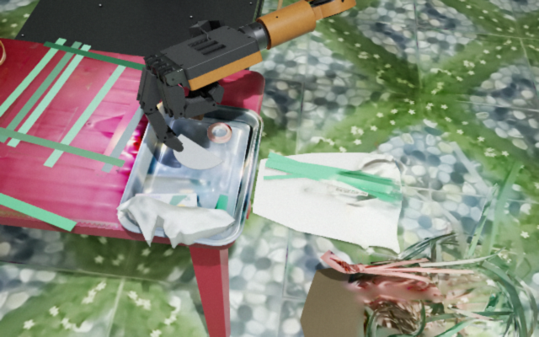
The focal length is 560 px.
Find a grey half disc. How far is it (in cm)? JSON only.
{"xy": [199, 157], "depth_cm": 100.3}
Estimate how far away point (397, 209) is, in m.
1.530
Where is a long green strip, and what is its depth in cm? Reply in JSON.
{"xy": [28, 210], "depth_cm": 91.4}
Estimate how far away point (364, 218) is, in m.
1.464
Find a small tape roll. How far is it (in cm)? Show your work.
Location: (229, 134)
Edge pixels: (207, 132), (232, 132)
Apparent size = 232 - 207 = 25 px
Physical size ~ 4.6 cm
Depth = focal length * physical size / apparent size = 560 * 4.6 / 25 = 103.0 cm
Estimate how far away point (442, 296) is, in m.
1.359
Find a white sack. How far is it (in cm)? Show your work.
Location: (321, 218)
Edge pixels: (256, 186), (396, 230)
Apparent size = sqrt((396 - 256)**2 + (230 - 186)**2) = 147 px
Physical size ~ 39.6 cm
Depth = focal length * physical size / apparent size = 560 * 39.6 / 147 = 150.9 cm
